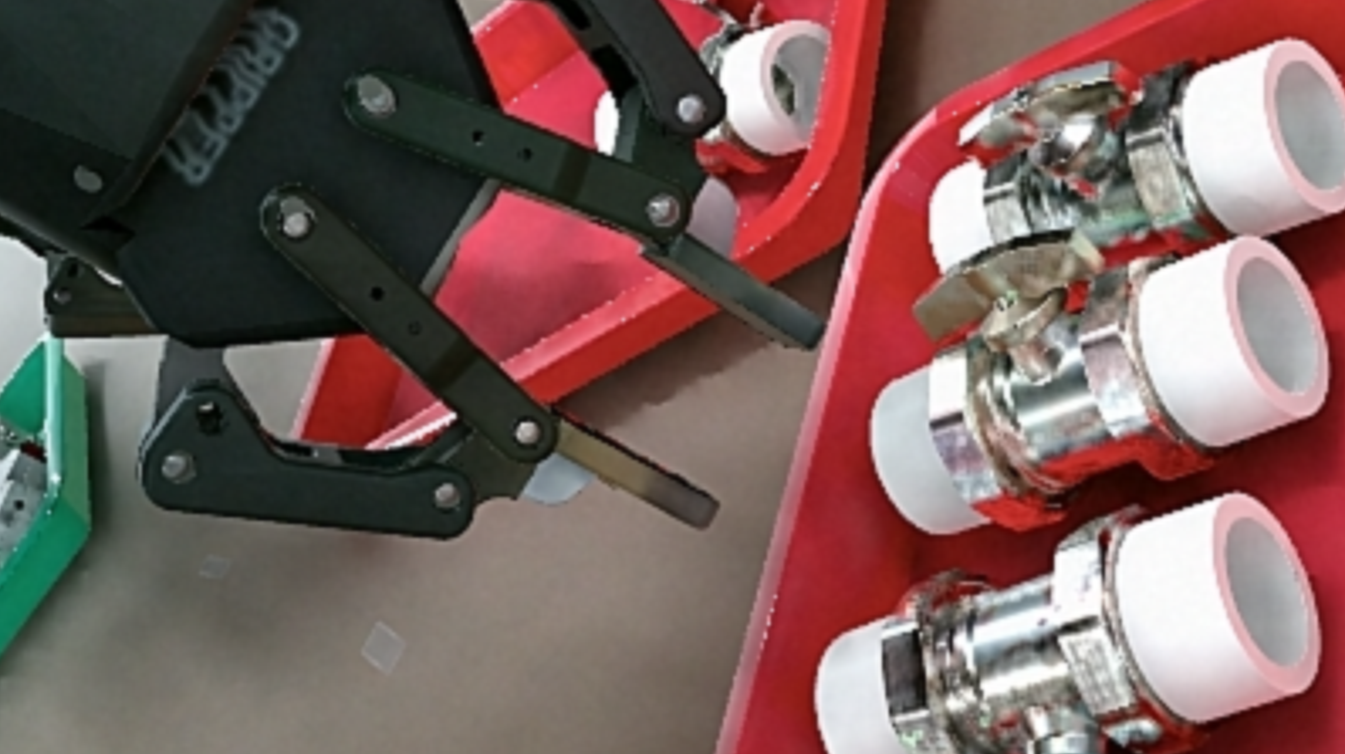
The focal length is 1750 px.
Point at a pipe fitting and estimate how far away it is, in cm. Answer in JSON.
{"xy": [1225, 309], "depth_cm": 35.5}
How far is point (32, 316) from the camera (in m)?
1.349
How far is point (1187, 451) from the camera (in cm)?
37.2
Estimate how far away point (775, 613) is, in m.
0.433
